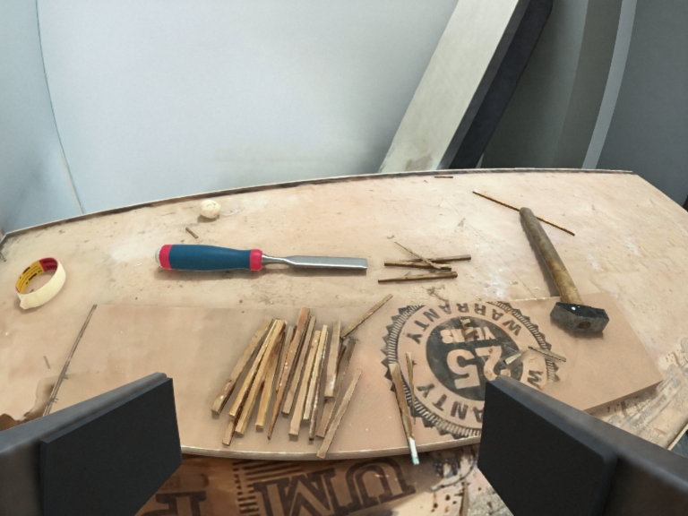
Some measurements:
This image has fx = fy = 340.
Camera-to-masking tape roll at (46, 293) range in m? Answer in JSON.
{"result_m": 0.347}

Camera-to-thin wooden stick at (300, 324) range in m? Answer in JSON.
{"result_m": 0.332}

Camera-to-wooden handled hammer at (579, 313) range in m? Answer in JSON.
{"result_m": 0.327}

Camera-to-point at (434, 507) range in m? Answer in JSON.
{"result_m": 0.216}

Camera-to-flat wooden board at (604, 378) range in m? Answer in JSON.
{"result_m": 0.283}

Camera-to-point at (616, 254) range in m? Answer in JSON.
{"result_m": 0.496}

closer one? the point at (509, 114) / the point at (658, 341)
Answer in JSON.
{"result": "point at (658, 341)"}

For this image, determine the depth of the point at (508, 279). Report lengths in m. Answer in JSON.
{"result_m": 0.434}

